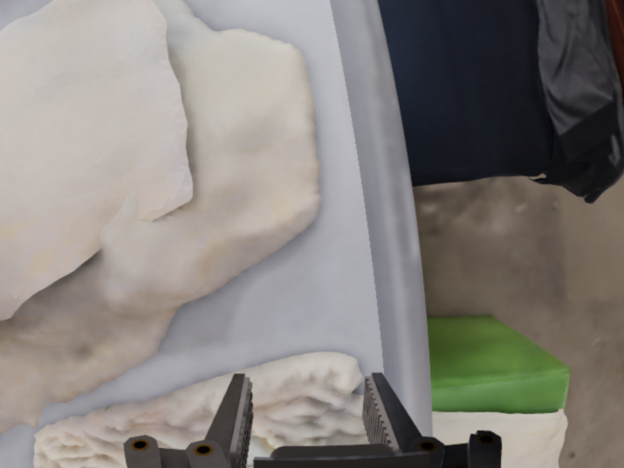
### Let me know the depth of the surface at x=566, y=98.
(A) 30.1cm
(B) 91.2cm
(C) 17.3cm
(D) 52.4cm
(D)

### Work out how far the surface at x=129, y=266 is from the surface at x=566, y=98.
(A) 59.0cm
(B) 28.1cm
(A)

### How far does the camera sit from the surface at x=188, y=106?
(A) 43.5cm
(B) 24.3cm
(B)

